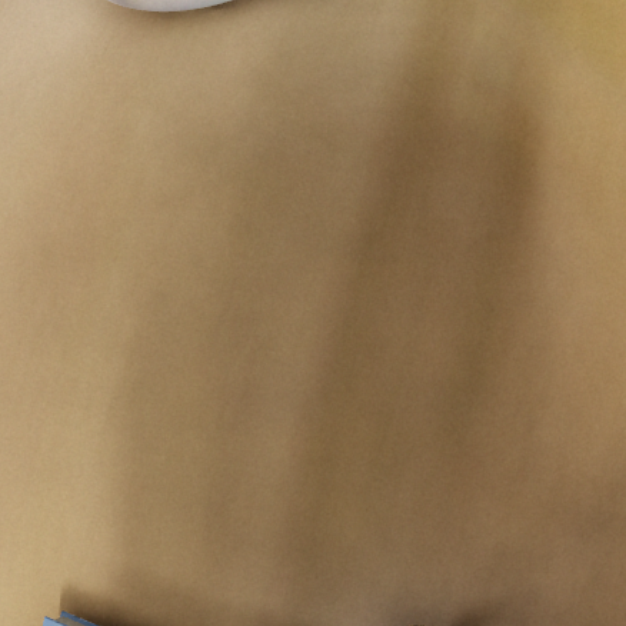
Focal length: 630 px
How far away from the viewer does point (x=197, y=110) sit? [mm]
125

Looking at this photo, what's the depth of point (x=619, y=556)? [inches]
3.6

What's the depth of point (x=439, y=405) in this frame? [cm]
10.3

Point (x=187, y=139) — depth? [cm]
12.4

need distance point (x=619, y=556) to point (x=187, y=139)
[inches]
4.4

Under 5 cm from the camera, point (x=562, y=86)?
no

